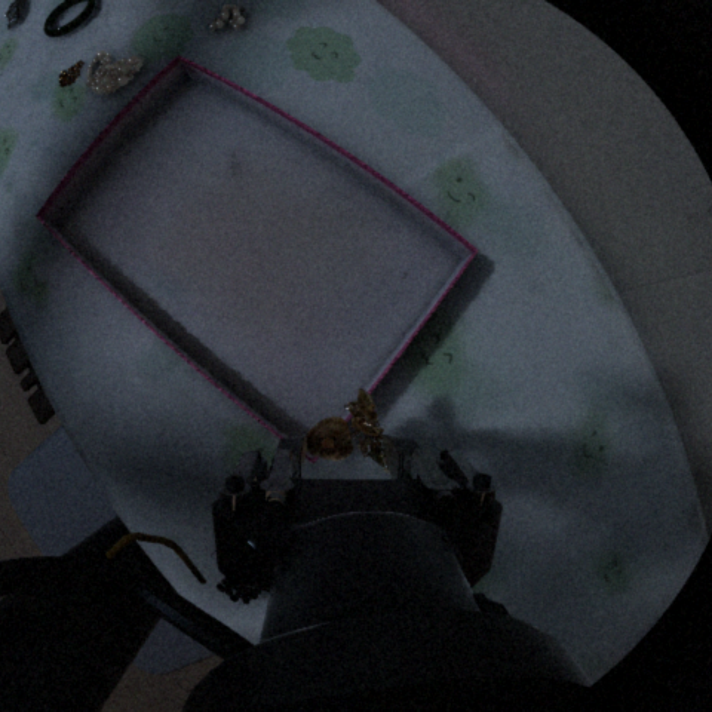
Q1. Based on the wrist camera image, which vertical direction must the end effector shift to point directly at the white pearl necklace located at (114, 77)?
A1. Up.

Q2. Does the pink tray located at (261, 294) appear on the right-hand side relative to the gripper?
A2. No.

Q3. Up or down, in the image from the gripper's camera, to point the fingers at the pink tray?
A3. Up.

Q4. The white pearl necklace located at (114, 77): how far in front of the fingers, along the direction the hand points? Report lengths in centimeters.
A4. 9.0 centimeters.

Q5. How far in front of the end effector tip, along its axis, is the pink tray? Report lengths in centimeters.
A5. 7.5 centimeters.

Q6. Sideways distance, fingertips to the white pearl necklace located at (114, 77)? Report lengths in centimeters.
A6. Left by 22.1 centimeters.

